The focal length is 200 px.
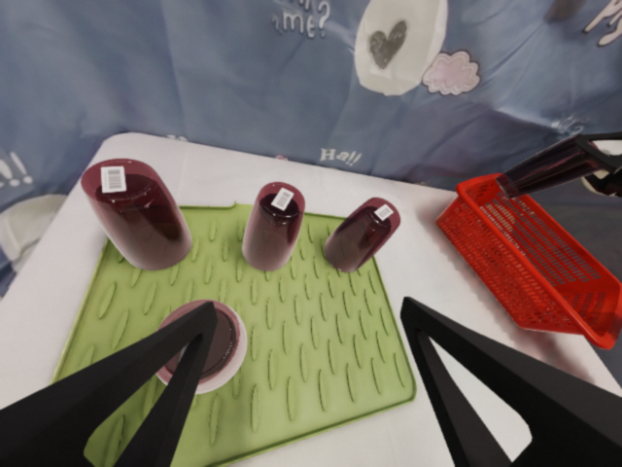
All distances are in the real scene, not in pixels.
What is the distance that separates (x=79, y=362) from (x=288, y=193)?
27.0 centimetres

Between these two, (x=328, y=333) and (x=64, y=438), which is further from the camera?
(x=328, y=333)

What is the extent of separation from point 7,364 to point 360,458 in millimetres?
366

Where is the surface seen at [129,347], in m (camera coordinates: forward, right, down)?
(0.065, -0.058, 0.037)

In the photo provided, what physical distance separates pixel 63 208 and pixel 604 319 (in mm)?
873

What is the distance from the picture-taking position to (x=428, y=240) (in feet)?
1.551

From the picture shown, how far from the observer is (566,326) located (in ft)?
1.140

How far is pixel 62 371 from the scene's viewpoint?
0.638 ft

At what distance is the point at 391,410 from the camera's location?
0.878ft

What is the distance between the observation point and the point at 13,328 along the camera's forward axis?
0.657 ft

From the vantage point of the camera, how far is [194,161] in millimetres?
378

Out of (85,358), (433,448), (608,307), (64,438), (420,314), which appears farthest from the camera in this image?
(608,307)

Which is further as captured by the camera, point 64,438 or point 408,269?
point 408,269

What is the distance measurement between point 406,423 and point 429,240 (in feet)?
1.135

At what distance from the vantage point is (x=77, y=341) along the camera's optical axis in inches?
8.20

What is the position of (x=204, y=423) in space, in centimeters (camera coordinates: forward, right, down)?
(20.6, -10.8, 19.3)

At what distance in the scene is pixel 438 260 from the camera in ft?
1.475
